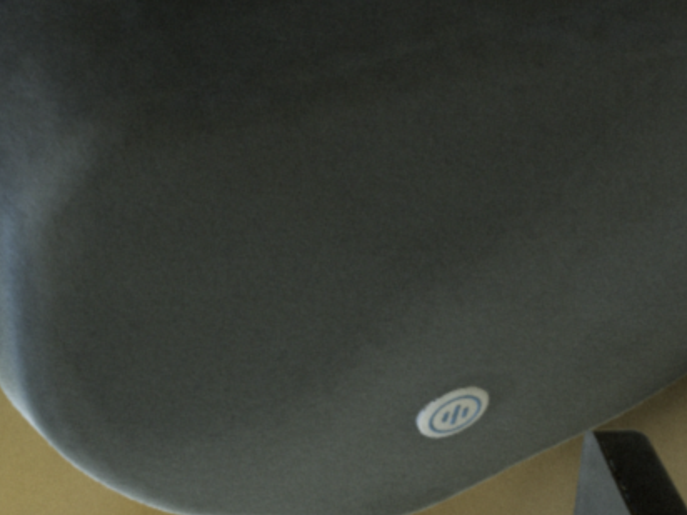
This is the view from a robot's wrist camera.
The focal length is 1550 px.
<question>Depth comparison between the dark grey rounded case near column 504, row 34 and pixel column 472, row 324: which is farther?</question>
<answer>pixel column 472, row 324</answer>
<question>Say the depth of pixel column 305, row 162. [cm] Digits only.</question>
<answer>33.1</answer>
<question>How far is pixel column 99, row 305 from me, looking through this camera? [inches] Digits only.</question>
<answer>13.4</answer>
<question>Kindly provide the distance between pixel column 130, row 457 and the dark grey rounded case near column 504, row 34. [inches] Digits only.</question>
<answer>5.7</answer>
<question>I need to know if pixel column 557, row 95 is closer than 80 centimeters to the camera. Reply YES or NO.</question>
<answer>YES</answer>
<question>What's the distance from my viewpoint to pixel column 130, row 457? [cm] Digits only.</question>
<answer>39.3</answer>
